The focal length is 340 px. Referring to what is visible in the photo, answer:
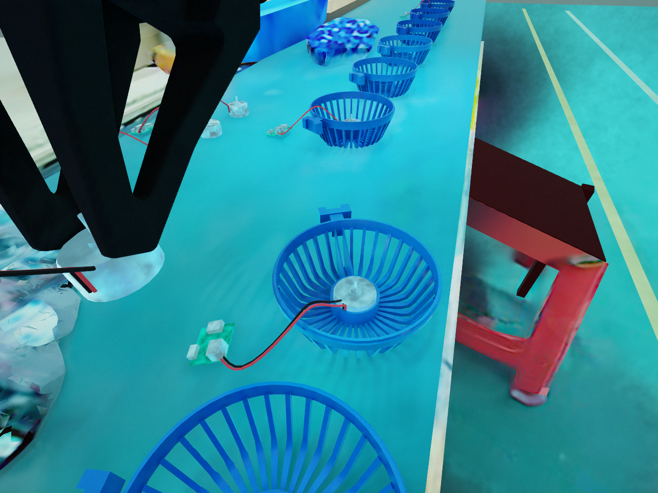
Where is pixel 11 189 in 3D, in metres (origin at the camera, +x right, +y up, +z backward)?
(-0.077, 0.014, -0.083)

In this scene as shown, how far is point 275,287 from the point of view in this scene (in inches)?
6.58

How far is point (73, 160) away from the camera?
0.070m

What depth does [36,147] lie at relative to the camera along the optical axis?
0.339 meters

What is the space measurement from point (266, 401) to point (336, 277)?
9.8 cm

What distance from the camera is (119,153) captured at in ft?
0.253

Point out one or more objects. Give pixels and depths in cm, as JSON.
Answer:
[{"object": "red plastic stool", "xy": [572, 246], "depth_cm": 63.4}, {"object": "blue fan grille", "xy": [220, 400], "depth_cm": 12.1}, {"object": "electronic component", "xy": [209, 347], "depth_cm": 16.7}]

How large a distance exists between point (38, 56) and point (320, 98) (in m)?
0.333

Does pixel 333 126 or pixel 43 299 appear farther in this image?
pixel 333 126

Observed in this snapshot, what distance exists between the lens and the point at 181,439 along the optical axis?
116mm

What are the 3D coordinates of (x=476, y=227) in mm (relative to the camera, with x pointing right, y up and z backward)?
(294, 37, -678)

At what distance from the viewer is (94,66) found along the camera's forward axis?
0.065 meters

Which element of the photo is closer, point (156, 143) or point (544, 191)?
point (156, 143)

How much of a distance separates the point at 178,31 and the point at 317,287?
14.6cm

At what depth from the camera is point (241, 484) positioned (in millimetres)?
127

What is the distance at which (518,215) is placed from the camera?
0.653 metres

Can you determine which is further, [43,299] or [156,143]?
[43,299]

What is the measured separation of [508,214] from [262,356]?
632mm
